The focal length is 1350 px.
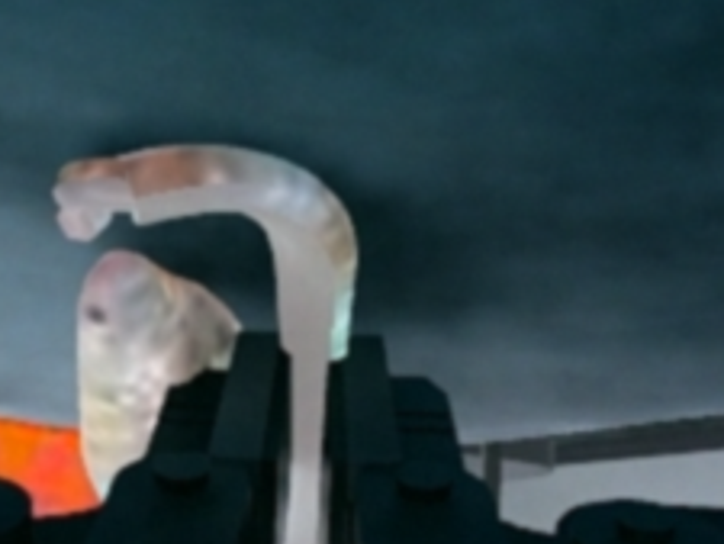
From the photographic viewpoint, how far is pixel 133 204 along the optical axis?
0.115 meters

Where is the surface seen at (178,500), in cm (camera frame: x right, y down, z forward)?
(-1.6, 1.9, 11.4)

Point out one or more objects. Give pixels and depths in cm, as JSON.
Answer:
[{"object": "curved whitish strip", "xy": [326, 291], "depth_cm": 13.6}]

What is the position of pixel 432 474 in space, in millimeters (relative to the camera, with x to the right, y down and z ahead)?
(6, 18, 118)

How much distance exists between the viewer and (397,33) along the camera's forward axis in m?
0.096

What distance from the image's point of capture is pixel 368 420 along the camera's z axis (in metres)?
0.134

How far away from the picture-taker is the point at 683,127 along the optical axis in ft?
0.363

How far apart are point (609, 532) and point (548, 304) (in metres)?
0.057

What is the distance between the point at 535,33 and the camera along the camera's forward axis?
0.312 ft

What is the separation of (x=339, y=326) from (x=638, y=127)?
1.75 inches

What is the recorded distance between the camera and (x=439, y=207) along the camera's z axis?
132 millimetres

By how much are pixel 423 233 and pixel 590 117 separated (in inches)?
1.35

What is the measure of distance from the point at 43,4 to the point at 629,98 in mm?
45

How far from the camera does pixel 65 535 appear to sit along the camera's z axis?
0.117 meters

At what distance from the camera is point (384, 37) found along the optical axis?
0.096 m
